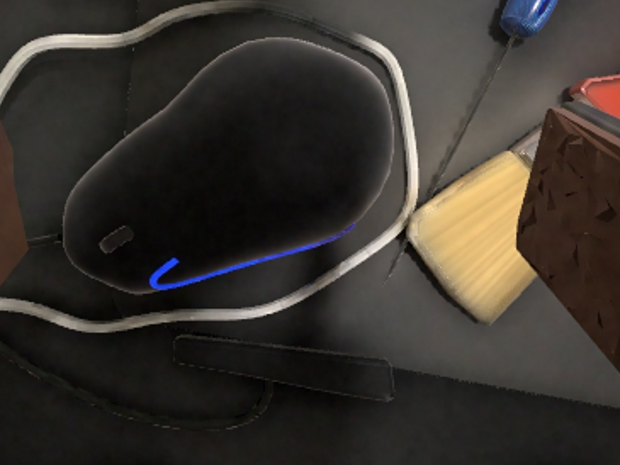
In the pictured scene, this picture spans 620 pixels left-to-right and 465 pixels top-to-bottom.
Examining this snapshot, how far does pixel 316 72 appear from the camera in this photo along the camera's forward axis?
0.151 meters

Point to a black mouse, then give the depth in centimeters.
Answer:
(269, 189), 14.5 centimeters

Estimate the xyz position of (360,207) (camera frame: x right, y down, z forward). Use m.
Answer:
(0.015, -0.008, 0.163)

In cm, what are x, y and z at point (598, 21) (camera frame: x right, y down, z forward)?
(10.3, -7.7, 19.0)

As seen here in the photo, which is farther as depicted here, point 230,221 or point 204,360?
point 204,360

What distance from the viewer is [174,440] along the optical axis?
0.194 m

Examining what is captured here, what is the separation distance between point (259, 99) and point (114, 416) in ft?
0.427

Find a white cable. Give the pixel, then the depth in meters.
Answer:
[2,85], 0.176 meters

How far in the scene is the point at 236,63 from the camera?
5.69 inches

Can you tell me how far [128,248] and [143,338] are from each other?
51 millimetres

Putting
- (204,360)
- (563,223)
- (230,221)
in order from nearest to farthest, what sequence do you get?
(563,223) < (230,221) < (204,360)

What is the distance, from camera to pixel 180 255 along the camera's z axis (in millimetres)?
154

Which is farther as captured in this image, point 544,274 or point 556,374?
point 556,374

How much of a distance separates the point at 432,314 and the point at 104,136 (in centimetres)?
13.8

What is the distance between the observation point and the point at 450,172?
0.190m

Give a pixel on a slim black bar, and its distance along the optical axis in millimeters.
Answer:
(357, 369), 185 millimeters

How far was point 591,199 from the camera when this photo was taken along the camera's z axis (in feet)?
0.238

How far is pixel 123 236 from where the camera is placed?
0.152 metres

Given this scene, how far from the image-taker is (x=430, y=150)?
0.190 metres
